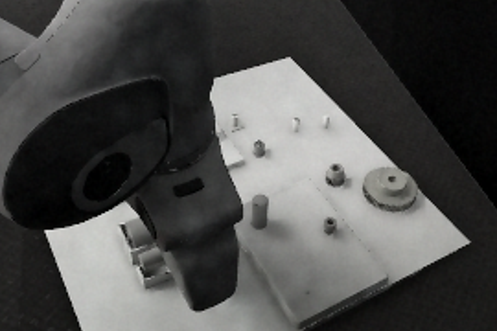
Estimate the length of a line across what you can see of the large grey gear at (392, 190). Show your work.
Physical size ~ 6.0 cm
Edges: (364, 181), (415, 198)
Size in pixels = sqrt((415 - 364)**2 + (198 - 181)**2) = 54 px
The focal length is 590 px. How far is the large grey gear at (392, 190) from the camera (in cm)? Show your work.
Depth = focal length * physical size / size in pixels = 590 * 6.0 / 54 = 65.6 cm
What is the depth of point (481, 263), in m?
0.621
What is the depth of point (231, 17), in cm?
94.2
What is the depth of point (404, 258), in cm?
61.3
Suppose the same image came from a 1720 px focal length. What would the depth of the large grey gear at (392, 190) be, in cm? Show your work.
Depth = focal length * physical size / size in pixels = 1720 * 6.0 / 54 = 191.1 cm
